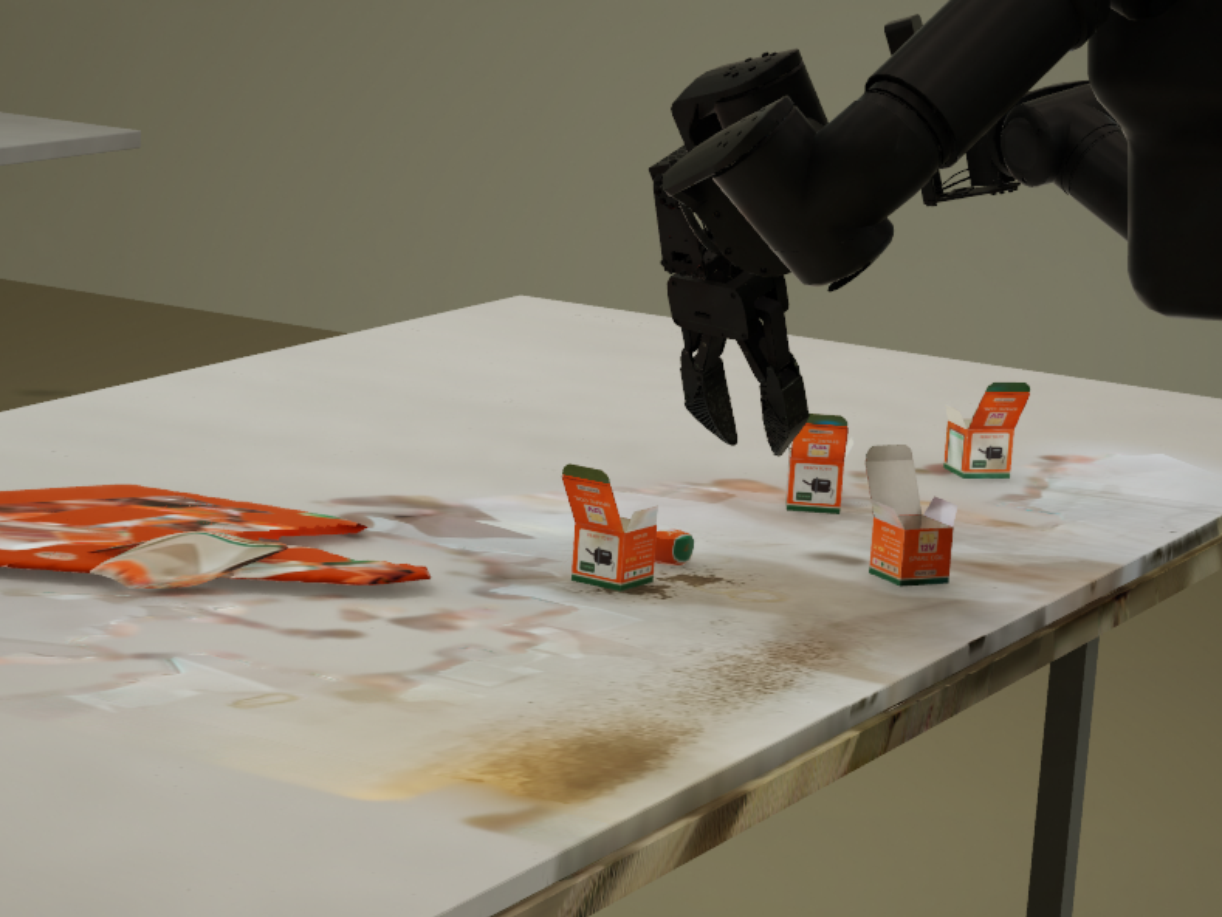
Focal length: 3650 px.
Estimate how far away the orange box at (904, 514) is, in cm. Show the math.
True span ≈ 6.7 cm
Edge pixels: (873, 516), (955, 513)
Span in pixels = sqrt((955 - 873)^2 + (516 - 513)^2) = 82 px
Depth = focal length * true span / span in pixels = 3650 * 6.7 / 82 = 298.2 cm
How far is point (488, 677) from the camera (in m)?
2.630
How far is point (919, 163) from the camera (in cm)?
250.8
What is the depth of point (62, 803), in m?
2.272
